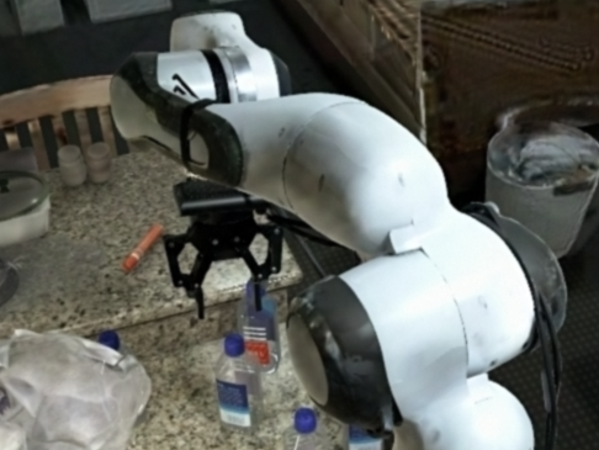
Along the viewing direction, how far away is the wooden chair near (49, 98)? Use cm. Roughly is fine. around 202 centimetres
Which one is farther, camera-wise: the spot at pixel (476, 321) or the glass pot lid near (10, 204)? the glass pot lid near (10, 204)
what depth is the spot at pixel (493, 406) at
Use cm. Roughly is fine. around 69 centimetres
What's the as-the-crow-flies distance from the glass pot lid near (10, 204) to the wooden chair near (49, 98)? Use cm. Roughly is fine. around 38 centimetres
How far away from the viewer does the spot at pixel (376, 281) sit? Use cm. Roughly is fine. around 68 centimetres
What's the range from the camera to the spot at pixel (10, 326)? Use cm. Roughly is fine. around 159 centimetres
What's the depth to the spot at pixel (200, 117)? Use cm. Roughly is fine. around 84 centimetres
